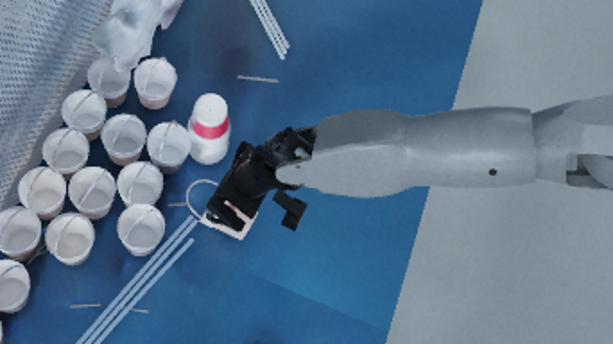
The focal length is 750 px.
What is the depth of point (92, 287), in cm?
120.0
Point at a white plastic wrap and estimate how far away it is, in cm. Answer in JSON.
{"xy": [140, 11], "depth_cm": 130.7}
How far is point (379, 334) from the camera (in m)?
1.223
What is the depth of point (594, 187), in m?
0.918
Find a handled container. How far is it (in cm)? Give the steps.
Pixel: (67, 239)
Endpoints: (53, 220), (89, 256)
Size in pixels = √((89 - 53)² + (256 - 220)²) = 51 px
Physical size ≈ 8.0 cm
Distance from the camera = focal length · physical size / size in pixels = 750 · 8.0 / 51 = 117.6 cm
